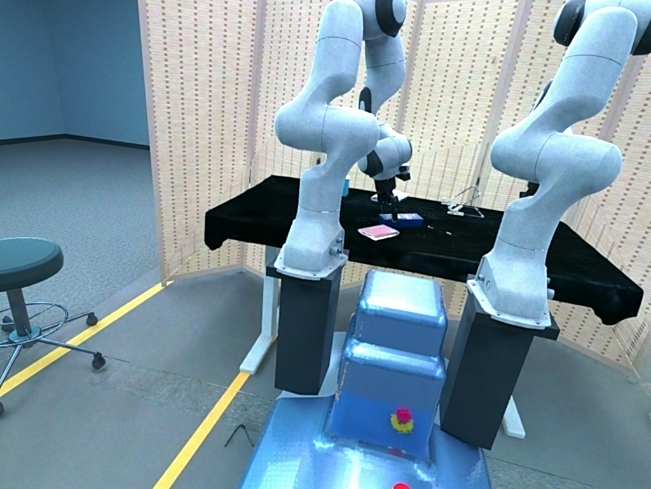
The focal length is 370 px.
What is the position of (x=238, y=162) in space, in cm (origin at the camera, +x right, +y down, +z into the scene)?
(-51.3, -47.9, 216.2)

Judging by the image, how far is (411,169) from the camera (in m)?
2.108

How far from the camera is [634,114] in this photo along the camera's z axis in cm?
164.0

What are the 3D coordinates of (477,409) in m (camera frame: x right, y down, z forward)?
(0.405, 0.437, 0.981)

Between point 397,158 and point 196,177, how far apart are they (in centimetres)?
133.2

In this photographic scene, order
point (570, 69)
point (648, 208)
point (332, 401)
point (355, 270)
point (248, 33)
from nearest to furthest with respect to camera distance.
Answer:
1. point (570, 69)
2. point (332, 401)
3. point (648, 208)
4. point (248, 33)
5. point (355, 270)

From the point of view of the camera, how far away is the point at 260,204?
4.815ft

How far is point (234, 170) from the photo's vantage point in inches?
85.49

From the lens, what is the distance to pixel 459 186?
1926 millimetres

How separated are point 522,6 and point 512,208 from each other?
1.289 metres

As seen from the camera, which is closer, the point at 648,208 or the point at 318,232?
the point at 318,232

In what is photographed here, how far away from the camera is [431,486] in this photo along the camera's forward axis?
87.1 cm

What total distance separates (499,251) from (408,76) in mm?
1488

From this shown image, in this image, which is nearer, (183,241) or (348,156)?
(348,156)

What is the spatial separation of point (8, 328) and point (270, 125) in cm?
159.3

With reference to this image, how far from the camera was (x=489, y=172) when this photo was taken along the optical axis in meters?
1.839

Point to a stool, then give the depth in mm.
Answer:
(20, 267), 1300 mm

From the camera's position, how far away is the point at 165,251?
213.9 cm
